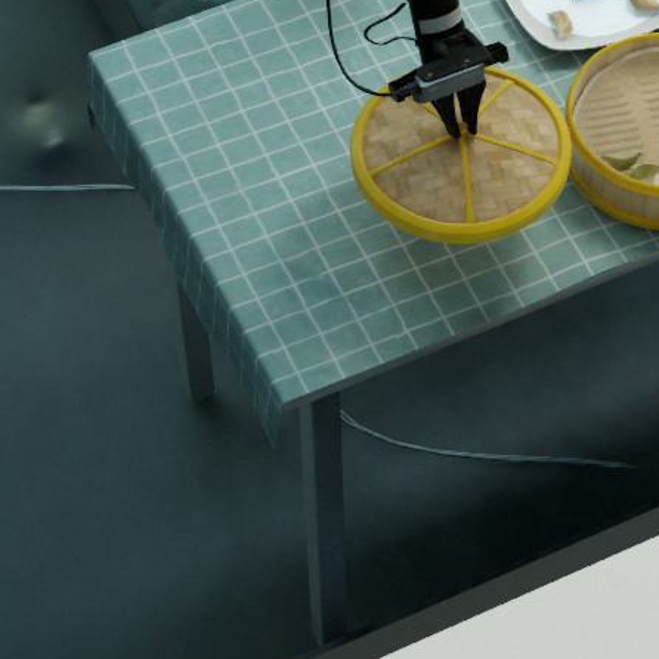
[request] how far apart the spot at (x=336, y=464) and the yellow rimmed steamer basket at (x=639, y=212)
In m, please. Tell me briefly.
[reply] The distance is about 0.49m.
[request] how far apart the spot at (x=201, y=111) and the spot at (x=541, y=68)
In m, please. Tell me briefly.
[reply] The distance is about 0.44m.
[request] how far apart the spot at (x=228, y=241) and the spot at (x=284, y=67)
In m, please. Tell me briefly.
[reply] The distance is about 0.29m.
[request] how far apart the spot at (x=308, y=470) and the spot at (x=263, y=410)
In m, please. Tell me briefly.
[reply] The distance is about 0.22m.
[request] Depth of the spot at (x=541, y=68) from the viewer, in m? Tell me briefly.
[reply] I'd say 2.86m.
